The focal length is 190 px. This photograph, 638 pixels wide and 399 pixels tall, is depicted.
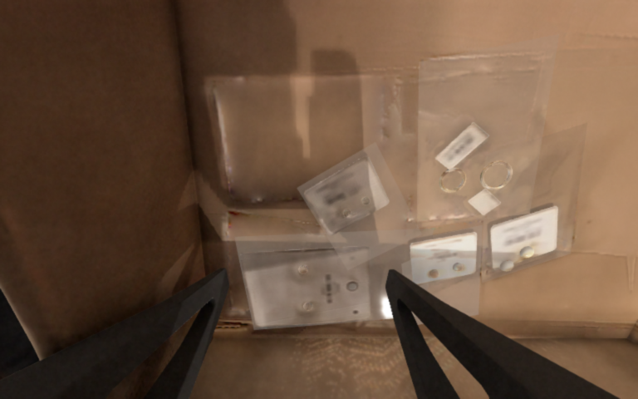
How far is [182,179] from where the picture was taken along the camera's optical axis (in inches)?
3.61

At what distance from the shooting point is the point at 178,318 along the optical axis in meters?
0.068

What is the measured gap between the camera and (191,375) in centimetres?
7.7

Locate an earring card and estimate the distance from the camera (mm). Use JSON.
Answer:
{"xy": [287, 286], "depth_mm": 118}

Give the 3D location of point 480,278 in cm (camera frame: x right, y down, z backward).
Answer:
(10.6, 5.2, -12.3)

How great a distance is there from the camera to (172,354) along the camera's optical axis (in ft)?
0.293

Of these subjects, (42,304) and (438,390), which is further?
(438,390)

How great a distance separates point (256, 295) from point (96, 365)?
0.079 m

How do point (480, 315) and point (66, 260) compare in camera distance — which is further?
point (480, 315)

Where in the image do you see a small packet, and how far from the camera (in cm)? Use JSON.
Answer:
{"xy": [347, 210], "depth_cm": 10.3}

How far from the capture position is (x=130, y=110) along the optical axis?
0.064 meters

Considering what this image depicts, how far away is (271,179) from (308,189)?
0.021m

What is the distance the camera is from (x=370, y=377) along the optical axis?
10.9 cm

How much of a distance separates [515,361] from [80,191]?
12.3cm

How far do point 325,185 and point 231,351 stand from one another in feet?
0.403

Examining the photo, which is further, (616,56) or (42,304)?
(616,56)

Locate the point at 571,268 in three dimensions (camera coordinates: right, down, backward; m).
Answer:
(0.167, 0.045, -0.123)

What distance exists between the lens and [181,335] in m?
0.095

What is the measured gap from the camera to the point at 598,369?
11.8 centimetres
